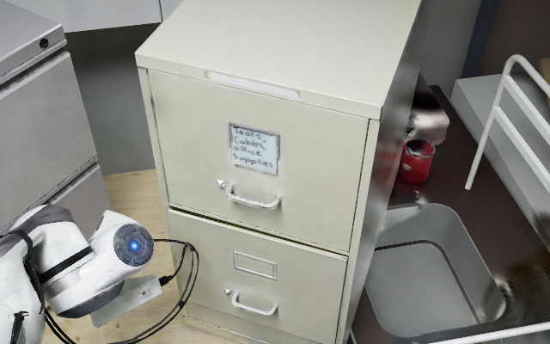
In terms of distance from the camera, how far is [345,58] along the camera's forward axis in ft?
2.972

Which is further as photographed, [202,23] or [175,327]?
[175,327]

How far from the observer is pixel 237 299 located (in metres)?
1.276

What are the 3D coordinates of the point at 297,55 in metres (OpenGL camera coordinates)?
(0.034, 0.175, -0.910)

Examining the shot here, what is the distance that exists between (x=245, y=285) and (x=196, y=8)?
0.556m

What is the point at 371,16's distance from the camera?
991 millimetres

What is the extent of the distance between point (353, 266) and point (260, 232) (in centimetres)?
17.8

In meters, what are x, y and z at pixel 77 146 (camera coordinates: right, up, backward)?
(-0.426, 0.055, -1.307)

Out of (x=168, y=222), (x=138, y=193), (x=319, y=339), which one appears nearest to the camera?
(x=168, y=222)

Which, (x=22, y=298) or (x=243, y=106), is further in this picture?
(x=243, y=106)

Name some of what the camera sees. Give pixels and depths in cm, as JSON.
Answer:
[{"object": "red tin", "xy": [417, 160], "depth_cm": 174.0}, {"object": "paper note", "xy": [260, 153], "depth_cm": 96.0}]

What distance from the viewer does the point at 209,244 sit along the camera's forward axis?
46.16 inches

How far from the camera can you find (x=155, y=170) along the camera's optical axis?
71.90 inches

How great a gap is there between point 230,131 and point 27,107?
1.470ft

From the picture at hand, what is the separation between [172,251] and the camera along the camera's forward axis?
1253mm

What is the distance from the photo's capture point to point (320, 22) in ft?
3.203

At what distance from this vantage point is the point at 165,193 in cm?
112.5

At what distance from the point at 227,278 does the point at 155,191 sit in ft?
2.007
